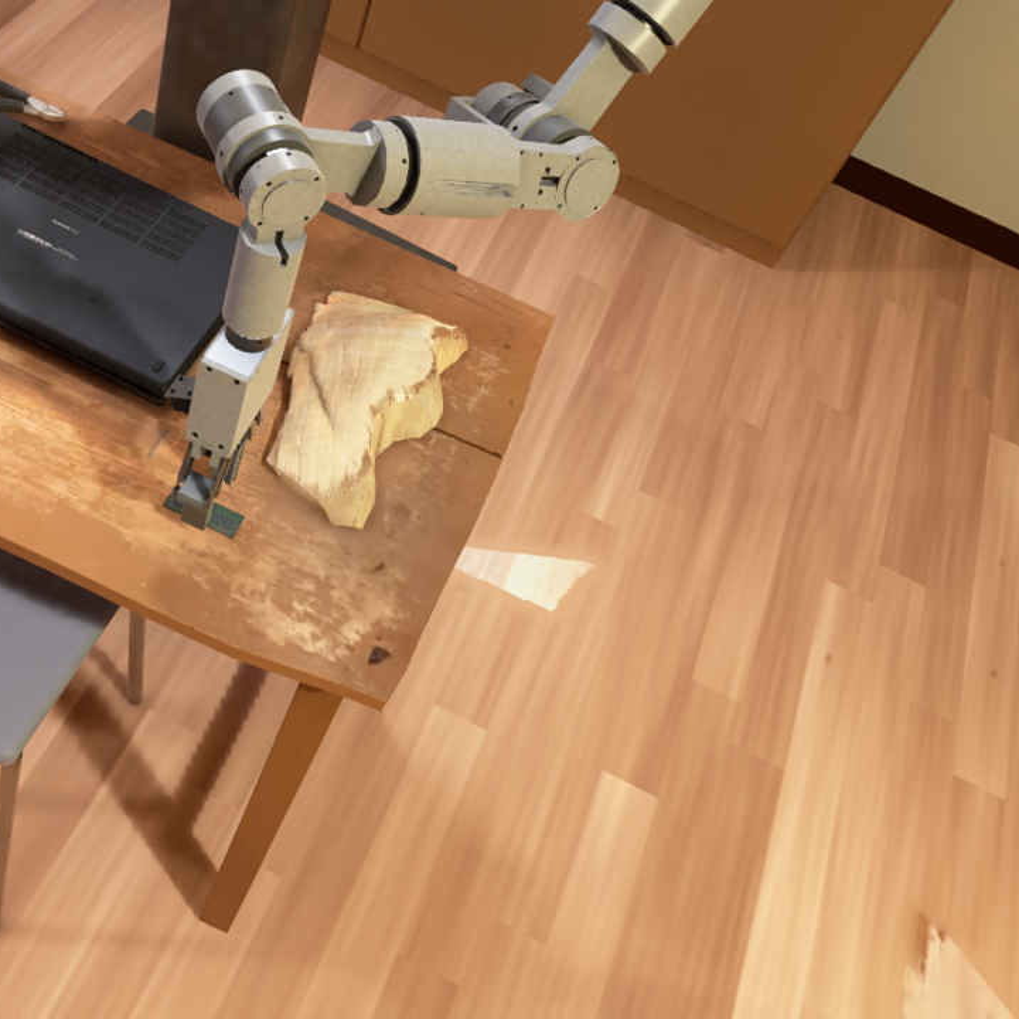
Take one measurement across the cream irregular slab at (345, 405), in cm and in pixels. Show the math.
Actual size ≈ 14.4 cm
Endpoints: (287, 384), (423, 435)
Size in pixels = √((423 − 287)² + (435 − 384)²) = 145 px
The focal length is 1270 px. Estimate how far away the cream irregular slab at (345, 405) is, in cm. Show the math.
Depth = focal length × actual size ÷ size in pixels = 1270 × 14.4 ÷ 145 = 126.1 cm
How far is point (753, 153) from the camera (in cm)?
268.3
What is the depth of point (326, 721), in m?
1.22
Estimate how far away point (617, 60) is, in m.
1.04
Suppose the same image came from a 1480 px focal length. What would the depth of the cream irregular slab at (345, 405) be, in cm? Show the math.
Depth = focal length × actual size ÷ size in pixels = 1480 × 14.4 ÷ 145 = 147.0 cm
